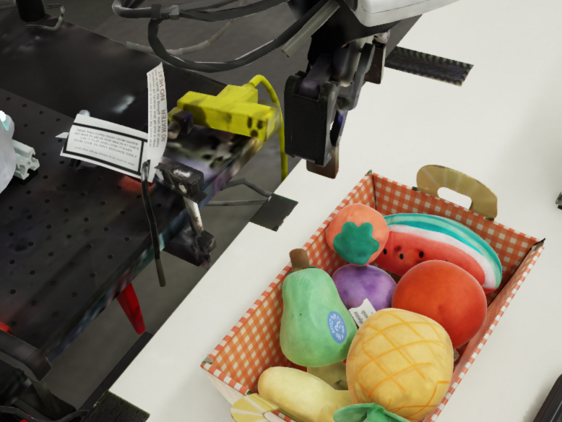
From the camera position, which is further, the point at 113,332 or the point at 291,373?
the point at 113,332

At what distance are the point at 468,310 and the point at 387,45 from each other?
6.100 feet

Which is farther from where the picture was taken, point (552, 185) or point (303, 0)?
point (552, 185)

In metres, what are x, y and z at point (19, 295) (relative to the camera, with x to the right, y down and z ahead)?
(-0.243, 0.078, 0.723)

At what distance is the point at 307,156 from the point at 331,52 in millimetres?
64

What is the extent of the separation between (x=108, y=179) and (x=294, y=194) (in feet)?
0.671

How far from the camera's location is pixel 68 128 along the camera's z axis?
0.886 meters

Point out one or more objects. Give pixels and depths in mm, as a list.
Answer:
- plush pineapple (391, 389): 550 mm
- light red plush fruit (363, 229): 668 mm
- green plush fruit (313, 298): 624 mm

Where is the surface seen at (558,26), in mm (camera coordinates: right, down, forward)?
(387, -257, 1069)

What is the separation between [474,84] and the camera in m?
0.990

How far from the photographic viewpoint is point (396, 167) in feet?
2.933

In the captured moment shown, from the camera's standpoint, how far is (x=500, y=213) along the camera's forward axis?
83.4cm

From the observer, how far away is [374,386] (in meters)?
0.555

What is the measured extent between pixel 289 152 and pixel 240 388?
8.39 inches

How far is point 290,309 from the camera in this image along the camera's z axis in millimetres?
635

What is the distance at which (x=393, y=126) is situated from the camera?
94.5 centimetres

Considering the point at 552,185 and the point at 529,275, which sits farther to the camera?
the point at 552,185

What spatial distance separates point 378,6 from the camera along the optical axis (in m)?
0.348
